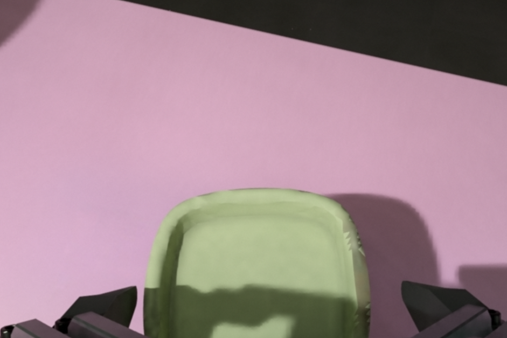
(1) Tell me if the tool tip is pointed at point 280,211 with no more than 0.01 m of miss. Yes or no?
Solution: No.
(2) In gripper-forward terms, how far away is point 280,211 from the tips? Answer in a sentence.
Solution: Along the gripper's pointing direction, point 280,211 lies ahead of the fingertips by 0.2 in.
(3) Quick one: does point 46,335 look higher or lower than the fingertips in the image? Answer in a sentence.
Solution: Point 46,335 is lower in the image.
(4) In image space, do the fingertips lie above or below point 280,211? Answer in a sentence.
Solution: The fingertips appear below point 280,211 in the photo.
